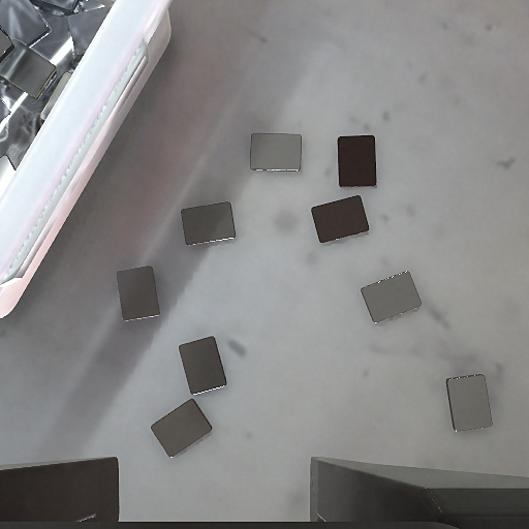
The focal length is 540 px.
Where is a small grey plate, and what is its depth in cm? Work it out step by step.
Location: (265, 150)
Edges: (250, 152), (301, 152)
Apparent size = 301 − 250 = 51 px
True size ≈ 1.9 cm
Distance = focal length × true size ÷ apparent size = 540 × 1.9 ÷ 51 = 20.1 cm
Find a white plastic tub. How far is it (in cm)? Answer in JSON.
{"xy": [50, 186], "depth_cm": 13.9}
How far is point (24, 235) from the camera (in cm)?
13.9
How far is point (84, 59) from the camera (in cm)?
14.0
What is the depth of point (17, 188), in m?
0.138
